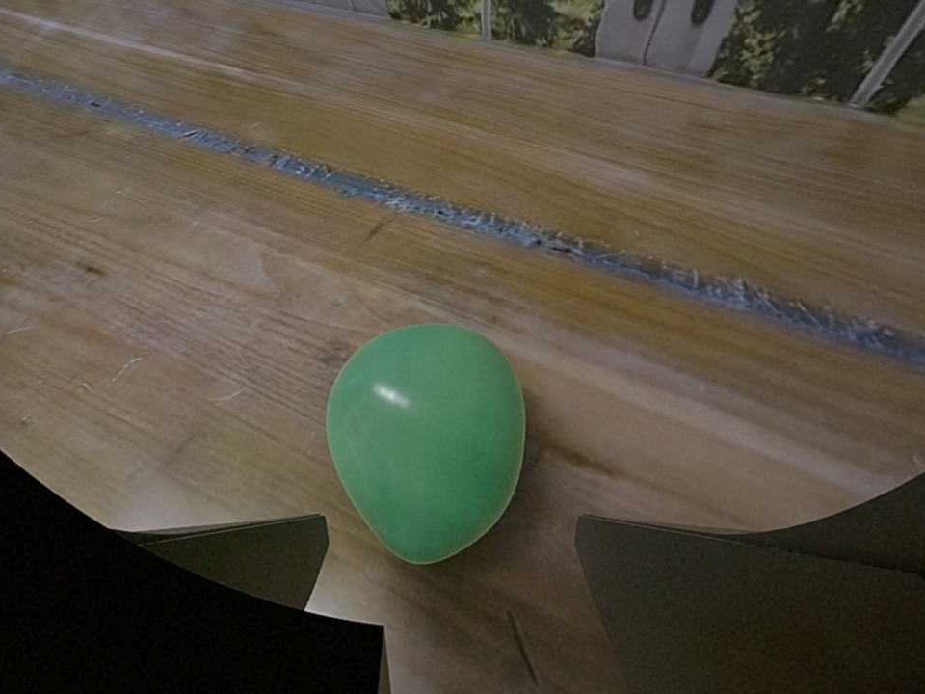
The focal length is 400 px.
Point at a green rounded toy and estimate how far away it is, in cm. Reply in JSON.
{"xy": [397, 410], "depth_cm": 10.8}
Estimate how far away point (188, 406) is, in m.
0.186
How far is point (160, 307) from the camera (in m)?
0.219
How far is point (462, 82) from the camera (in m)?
0.360
